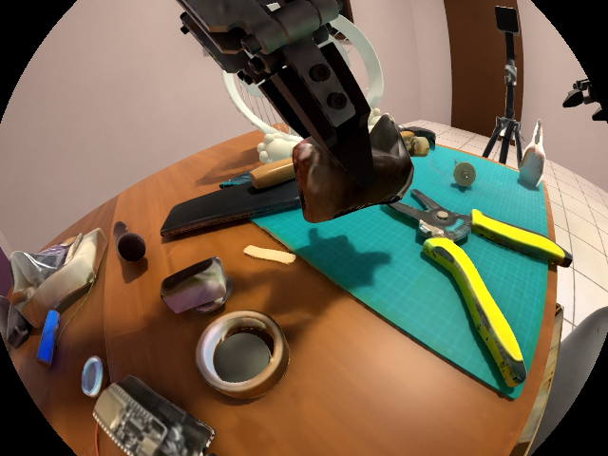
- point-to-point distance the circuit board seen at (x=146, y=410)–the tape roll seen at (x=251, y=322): 2.9 inches.
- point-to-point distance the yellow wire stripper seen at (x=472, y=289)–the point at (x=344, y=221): 4.3 inches.
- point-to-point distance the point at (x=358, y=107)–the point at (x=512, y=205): 8.4 inches.
